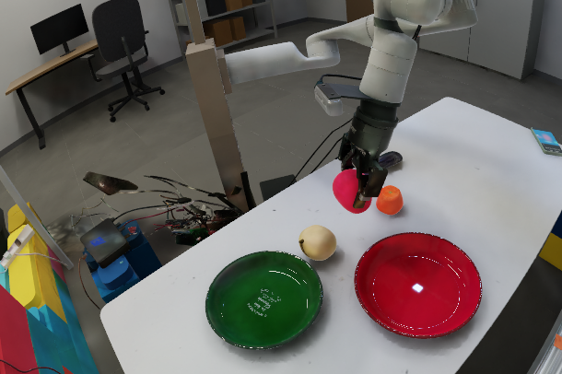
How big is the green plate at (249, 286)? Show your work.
Physical span: about 22.6 cm
Opposite edges: (205, 300), (322, 300)
Apparent span = 322 - 205 = 117 px
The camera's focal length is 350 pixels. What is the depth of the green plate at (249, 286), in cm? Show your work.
Depth = focal length * physical span / apparent span = 350 * 22.6 / 117 = 67.6 cm
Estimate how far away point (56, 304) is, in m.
1.122
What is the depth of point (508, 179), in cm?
86.5
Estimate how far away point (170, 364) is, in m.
0.581
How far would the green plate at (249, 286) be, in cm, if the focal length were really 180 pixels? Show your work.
Depth = focal length * physical span / apparent span = 180 * 22.6 / 117 = 34.8 cm
